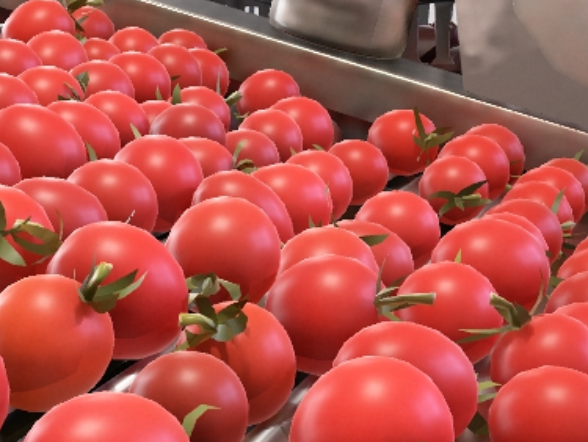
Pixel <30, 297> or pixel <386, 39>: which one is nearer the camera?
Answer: Pixel <30, 297>.
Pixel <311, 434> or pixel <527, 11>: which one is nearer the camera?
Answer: Pixel <311, 434>.
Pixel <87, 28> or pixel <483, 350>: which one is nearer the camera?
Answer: Pixel <483, 350>.
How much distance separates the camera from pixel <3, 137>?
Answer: Around 34.1 centimeters.
